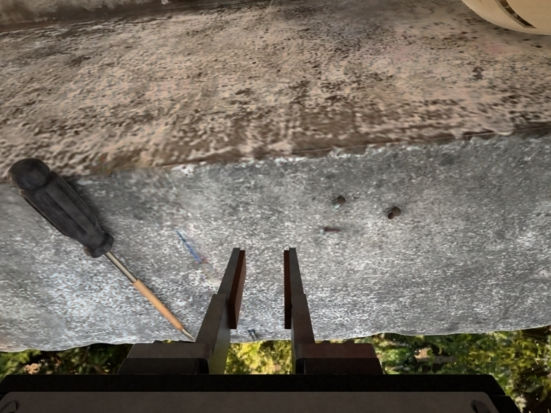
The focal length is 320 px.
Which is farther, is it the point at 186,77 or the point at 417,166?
the point at 186,77

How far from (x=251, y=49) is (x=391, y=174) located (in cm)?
20.7

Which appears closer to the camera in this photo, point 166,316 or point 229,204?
point 229,204

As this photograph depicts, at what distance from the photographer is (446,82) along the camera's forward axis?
225 mm

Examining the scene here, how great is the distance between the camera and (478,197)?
0.674 feet

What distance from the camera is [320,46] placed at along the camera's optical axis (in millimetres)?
305

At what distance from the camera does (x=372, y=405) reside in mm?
84

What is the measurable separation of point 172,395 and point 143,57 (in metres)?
0.347

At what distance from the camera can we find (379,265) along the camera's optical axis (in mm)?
257

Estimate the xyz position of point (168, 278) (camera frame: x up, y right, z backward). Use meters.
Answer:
(-0.060, -0.089, -0.273)

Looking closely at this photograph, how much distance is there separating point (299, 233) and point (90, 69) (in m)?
0.281

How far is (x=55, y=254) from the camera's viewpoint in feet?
0.828

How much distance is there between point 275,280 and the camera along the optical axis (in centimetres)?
27.4

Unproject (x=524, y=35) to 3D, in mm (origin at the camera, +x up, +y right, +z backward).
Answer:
(143, 208, -270)

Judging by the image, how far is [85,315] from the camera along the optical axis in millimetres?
318

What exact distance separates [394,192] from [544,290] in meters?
0.198

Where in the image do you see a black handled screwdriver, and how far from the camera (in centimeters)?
[60, 197], 18.8 centimeters
